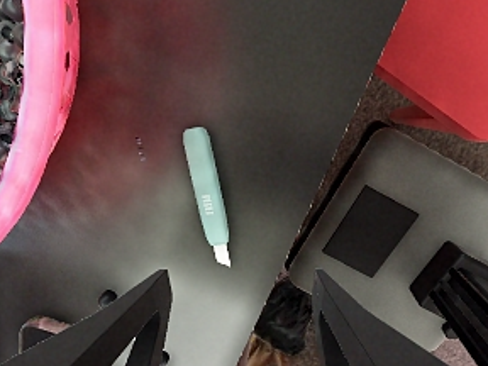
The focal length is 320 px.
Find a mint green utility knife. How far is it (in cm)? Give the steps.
Position in the image: (214, 207)
Opposite edges: (193, 128), (224, 264)
Size in pixels = sqrt((224 - 193)**2 + (264 - 128)**2) = 139 px
Physical size ~ 10.1 cm
Depth = focal length * physical size / size in pixels = 320 * 10.1 / 139 = 23.3 cm
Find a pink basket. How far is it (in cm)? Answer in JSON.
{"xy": [53, 29], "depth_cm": 11.7}
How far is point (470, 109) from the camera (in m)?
0.43
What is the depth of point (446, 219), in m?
0.77
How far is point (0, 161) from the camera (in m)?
0.20
